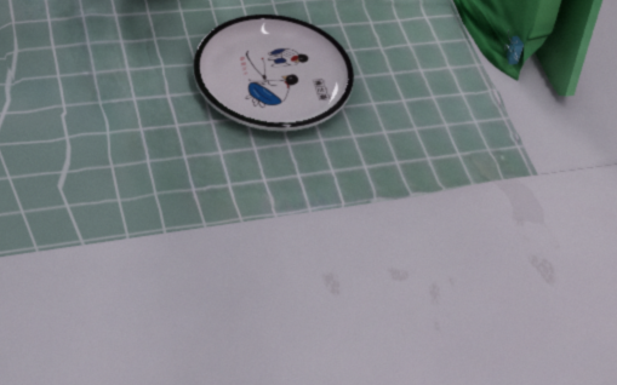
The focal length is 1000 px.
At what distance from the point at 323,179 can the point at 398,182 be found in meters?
0.085

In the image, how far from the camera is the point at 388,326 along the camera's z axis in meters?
1.010

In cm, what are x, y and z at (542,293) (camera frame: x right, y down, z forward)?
(25.1, 10.9, 105.3)

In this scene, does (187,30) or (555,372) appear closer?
(555,372)

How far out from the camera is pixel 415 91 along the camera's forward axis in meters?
1.228

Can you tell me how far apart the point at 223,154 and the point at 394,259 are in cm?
22.8

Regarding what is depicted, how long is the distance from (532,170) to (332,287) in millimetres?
300

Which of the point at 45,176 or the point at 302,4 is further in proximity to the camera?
the point at 302,4

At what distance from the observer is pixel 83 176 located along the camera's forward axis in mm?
1095

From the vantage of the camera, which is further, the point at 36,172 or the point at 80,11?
the point at 80,11

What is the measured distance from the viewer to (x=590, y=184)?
116.0 centimetres

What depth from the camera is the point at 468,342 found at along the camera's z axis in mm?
1006

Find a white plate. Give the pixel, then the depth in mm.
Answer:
[279,61], 1226 mm

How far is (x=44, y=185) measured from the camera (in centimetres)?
108.2

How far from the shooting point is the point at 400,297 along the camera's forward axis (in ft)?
3.391

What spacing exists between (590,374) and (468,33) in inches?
20.16

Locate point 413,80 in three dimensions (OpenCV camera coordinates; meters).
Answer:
(0.131, -0.139, 1.240)

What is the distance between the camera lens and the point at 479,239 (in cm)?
109.2
